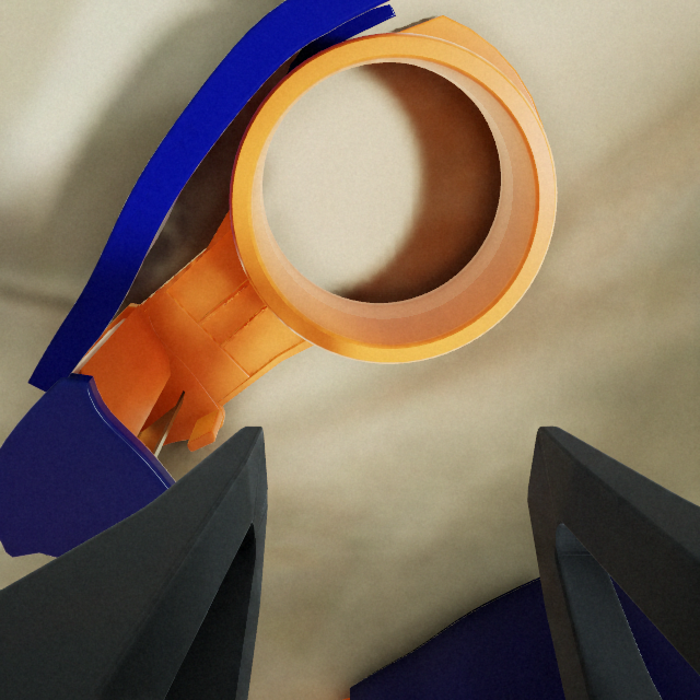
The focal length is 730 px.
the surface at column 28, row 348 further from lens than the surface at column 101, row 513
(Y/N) Y.
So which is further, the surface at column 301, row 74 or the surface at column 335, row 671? surface at column 335, row 671
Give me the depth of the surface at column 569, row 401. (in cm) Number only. 20.8
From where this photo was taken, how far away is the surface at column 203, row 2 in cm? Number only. 17.9
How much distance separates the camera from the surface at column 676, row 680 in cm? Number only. 18.4
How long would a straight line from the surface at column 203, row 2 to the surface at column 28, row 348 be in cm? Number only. 10.5
